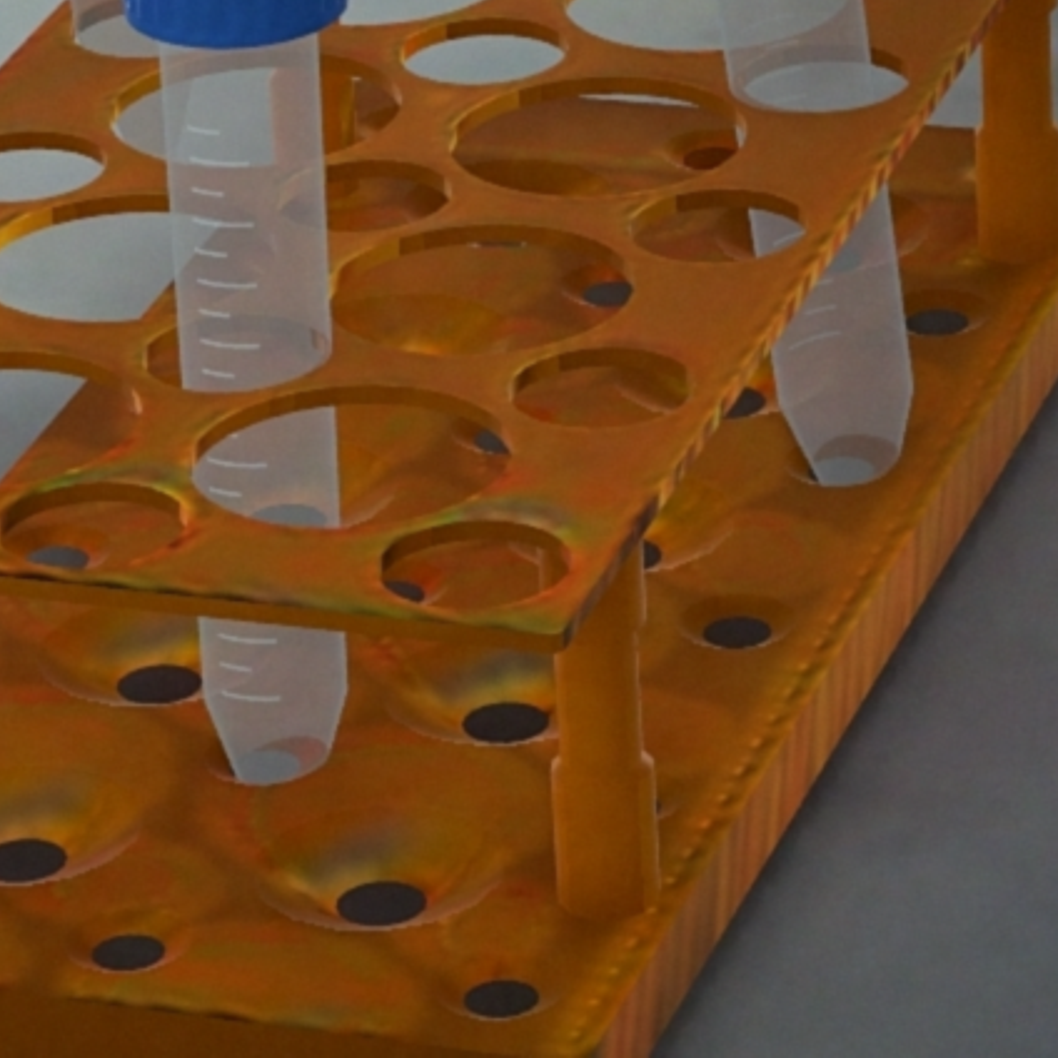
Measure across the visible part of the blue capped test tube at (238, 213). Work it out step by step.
Actual span ≈ 1.5 cm
Edge pixels: (170, 217), (326, 209)
Span in pixels = √((326 − 170)² + (217 − 209)²) = 156 px
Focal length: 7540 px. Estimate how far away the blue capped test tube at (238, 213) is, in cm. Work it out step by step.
Depth = focal length × actual span / span in pixels = 7540 × 1.5 / 156 = 72.5 cm
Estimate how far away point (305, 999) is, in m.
0.709
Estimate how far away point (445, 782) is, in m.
0.746
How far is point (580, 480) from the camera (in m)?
0.704
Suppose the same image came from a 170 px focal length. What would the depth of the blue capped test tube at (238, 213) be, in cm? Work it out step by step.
Depth = focal length × actual span / span in pixels = 170 × 1.5 / 156 = 1.6 cm
